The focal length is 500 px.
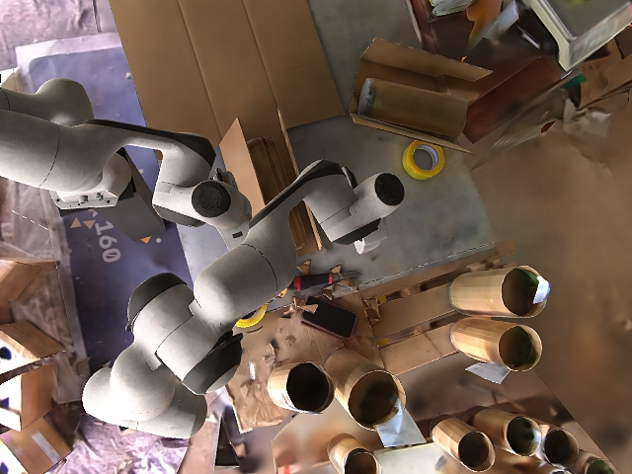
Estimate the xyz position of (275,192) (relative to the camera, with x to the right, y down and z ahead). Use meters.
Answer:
(-0.114, -0.125, 1.406)

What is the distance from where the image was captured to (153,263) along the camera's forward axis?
2.163 m

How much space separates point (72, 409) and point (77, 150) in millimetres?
1597

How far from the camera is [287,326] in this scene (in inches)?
58.23

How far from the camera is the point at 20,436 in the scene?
1.761 metres

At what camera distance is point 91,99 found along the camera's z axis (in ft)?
7.251

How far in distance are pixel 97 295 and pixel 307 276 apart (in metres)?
1.088

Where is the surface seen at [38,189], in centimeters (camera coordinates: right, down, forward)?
(-117.3, -20.2, 212.9)

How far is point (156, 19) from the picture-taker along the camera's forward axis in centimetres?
153.8

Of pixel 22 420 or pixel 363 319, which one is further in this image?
pixel 22 420

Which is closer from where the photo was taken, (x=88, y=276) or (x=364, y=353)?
(x=364, y=353)

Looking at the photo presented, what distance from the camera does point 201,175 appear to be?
99.9 centimetres

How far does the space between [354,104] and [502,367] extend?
0.897m

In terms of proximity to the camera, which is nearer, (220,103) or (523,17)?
(220,103)

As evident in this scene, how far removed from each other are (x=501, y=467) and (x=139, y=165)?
71.93 inches

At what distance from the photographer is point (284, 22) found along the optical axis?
1.612 meters

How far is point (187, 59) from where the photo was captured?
153.6 cm
